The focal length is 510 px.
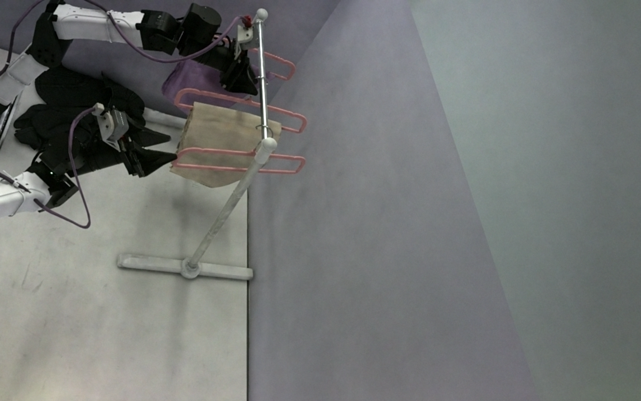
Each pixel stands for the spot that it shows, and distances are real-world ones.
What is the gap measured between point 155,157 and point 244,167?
0.416m

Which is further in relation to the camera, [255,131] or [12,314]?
[255,131]

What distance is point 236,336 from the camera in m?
1.403

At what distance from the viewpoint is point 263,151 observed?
3.572 ft

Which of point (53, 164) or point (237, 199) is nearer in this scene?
point (53, 164)

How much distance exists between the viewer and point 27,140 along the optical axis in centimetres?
137.2

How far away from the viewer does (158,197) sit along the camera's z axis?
151.1 cm

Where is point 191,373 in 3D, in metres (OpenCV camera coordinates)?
(-0.327, 0.437, 1.282)

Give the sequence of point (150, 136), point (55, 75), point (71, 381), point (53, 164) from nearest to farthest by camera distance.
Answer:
point (53, 164), point (150, 136), point (71, 381), point (55, 75)

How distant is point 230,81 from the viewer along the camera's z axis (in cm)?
117.5

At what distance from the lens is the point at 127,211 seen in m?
1.431

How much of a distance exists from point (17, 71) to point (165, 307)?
669mm

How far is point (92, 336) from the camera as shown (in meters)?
1.204

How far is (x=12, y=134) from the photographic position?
1.373 m

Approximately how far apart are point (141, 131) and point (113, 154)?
0.079 metres

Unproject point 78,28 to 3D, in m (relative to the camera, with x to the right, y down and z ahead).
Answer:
(-0.515, -0.365, 1.075)

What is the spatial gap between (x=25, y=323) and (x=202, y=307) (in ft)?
1.391
